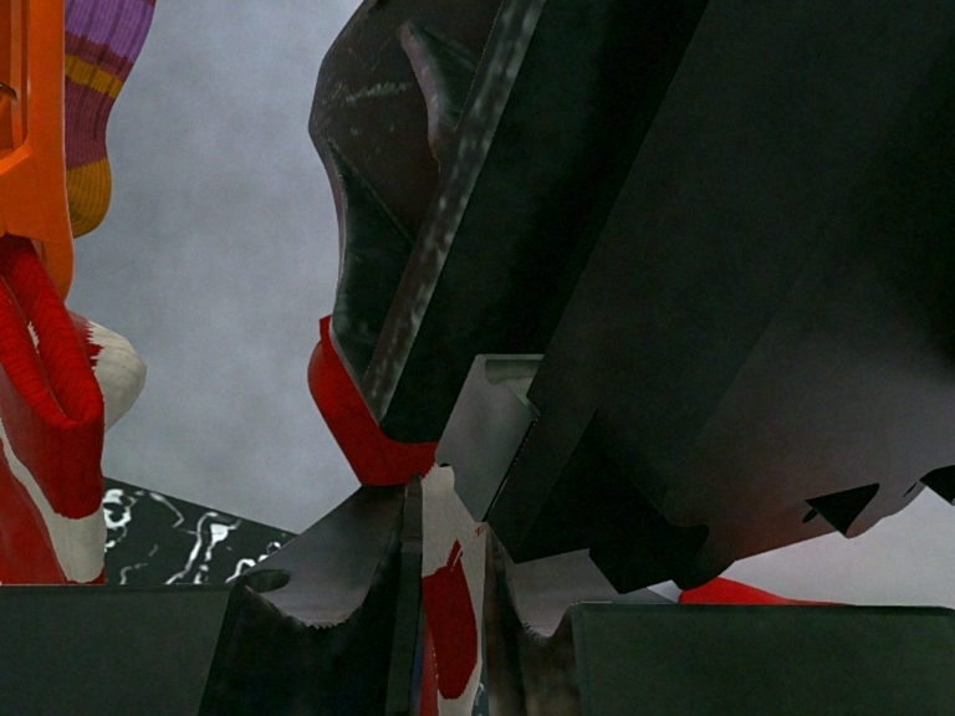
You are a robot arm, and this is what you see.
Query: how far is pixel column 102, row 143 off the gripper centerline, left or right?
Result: left: 18.6 cm
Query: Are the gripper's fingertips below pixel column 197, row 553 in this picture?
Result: nope
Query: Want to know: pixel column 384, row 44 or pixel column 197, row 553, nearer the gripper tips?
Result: pixel column 384, row 44
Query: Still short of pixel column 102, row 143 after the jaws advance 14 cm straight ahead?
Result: yep
